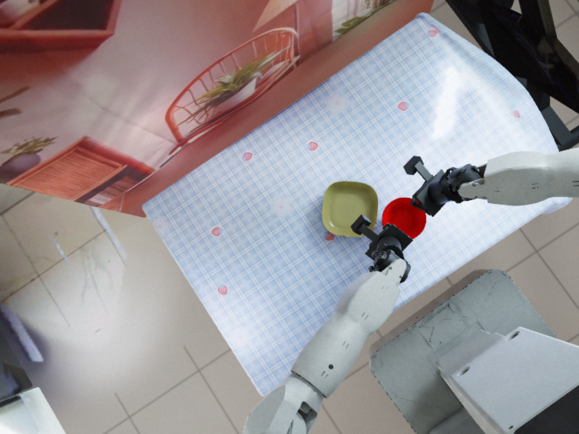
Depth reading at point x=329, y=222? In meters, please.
About 1.52 meters.
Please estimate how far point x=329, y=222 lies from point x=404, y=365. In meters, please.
About 0.52 meters.
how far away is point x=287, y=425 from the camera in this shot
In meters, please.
About 1.09 meters.
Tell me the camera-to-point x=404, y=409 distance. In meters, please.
About 1.68 meters.
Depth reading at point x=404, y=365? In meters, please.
About 1.69 meters.
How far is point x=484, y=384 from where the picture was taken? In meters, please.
About 0.98 meters.
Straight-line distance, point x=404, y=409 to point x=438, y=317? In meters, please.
About 0.29 meters.
